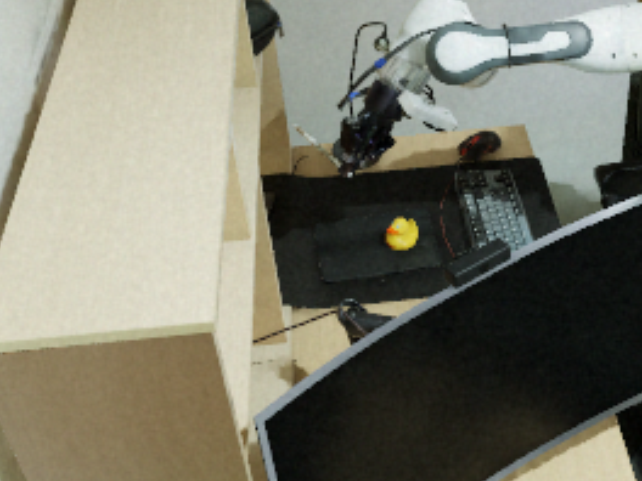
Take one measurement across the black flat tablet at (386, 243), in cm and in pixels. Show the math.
Real size ≈ 25.1 cm
Endpoints: (318, 254), (434, 236)
Size in pixels = √((434 − 318)² + (254 − 236)²) = 117 px
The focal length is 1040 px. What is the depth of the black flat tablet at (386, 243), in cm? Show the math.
Depth = focal length × real size ÷ size in pixels = 1040 × 25.1 ÷ 117 = 223.1 cm
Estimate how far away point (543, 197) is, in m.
2.341
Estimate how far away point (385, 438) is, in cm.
143.0
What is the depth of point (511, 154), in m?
2.474
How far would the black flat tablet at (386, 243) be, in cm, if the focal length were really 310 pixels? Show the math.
Depth = focal length × real size ÷ size in pixels = 310 × 25.1 ÷ 117 = 66.5 cm
